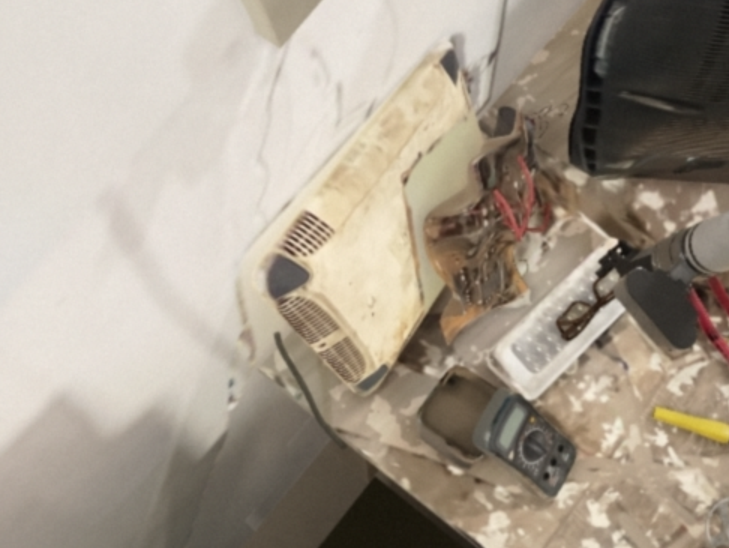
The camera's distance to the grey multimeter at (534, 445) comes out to 102.4 centimetres.
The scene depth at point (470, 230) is 107.6 centimetres.
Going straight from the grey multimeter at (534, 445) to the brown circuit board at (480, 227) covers 27.0 centimetres.
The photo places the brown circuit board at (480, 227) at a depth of 108.4 centimetres.
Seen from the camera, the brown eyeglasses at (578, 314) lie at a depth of 111.6 centimetres.
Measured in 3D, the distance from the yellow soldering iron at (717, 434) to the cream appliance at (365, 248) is 50.3 centimetres.
